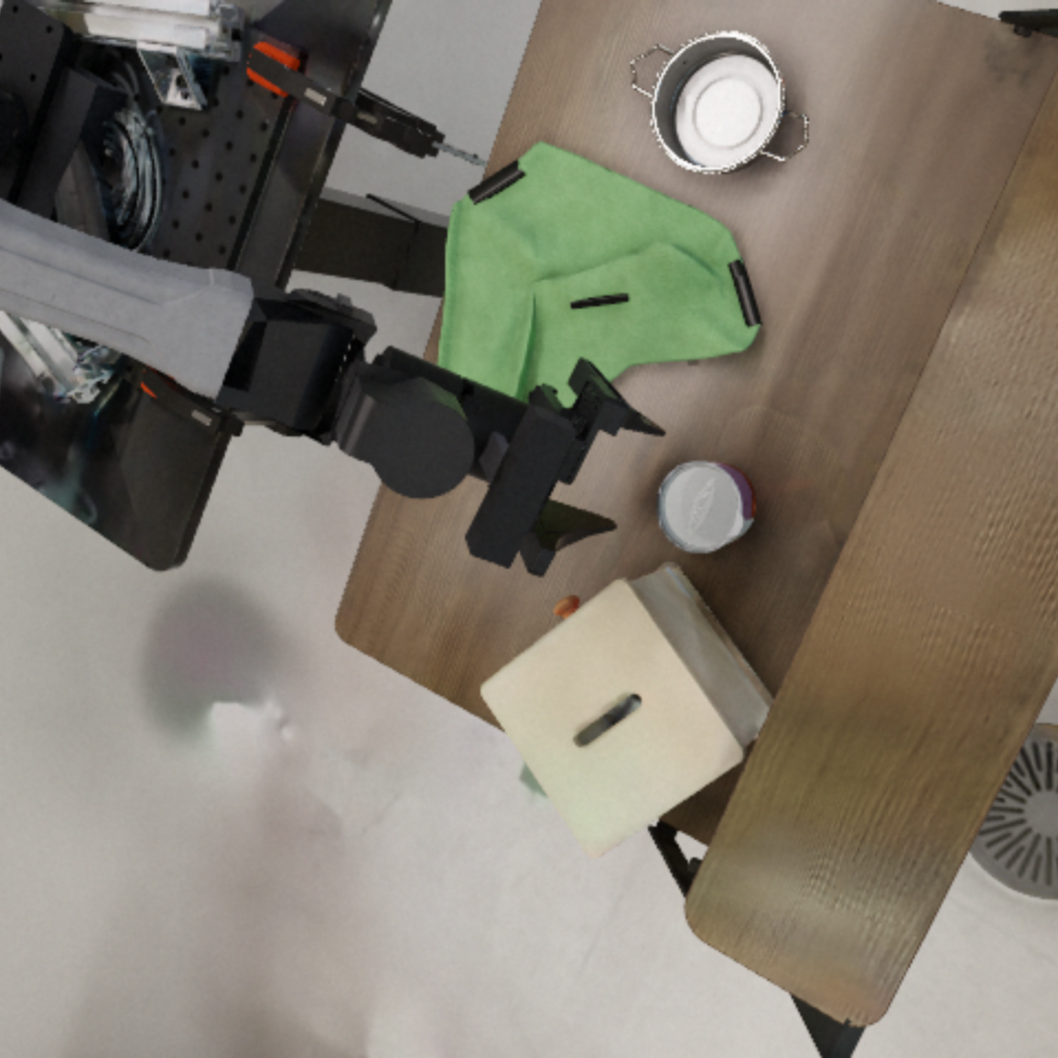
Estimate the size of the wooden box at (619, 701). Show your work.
True size ≈ 18.0 cm
Edge pixels: (526, 764), (724, 631)
Apparent size = sqrt((724 - 526)^2 + (764 - 631)^2) = 239 px
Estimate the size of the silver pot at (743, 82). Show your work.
True size ≈ 10.1 cm
Edge pixels: (703, 33), (738, 171)
Apparent size = sqrt((738 - 703)^2 + (171 - 33)^2) = 142 px
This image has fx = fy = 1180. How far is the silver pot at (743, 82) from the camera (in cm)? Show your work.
Depth = focal length * true size / apparent size = 1180 * 10.1 / 142 = 83.9 cm
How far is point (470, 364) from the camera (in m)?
0.954
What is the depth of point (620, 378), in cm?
91.4
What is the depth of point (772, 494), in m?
0.879
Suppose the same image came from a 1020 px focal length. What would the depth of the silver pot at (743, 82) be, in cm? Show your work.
Depth = focal length * true size / apparent size = 1020 * 10.1 / 142 = 72.5 cm
